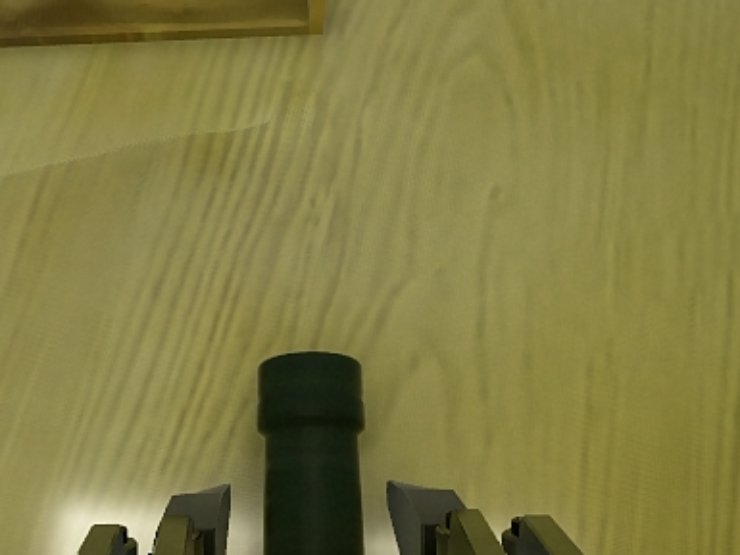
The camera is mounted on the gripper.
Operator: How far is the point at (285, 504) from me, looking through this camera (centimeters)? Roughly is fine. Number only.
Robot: 21
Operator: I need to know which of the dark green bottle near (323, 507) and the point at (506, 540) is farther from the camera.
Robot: dark green bottle near (323, 507)
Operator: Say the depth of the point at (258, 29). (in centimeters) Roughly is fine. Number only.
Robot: 31
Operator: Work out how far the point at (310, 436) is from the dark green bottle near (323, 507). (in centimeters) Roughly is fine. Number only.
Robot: 2
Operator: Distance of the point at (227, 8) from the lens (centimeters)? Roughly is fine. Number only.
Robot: 31
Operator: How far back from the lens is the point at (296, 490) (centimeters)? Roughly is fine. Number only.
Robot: 21
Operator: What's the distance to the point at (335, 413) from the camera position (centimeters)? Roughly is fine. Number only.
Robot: 22
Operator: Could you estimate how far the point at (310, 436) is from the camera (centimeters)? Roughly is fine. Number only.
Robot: 22
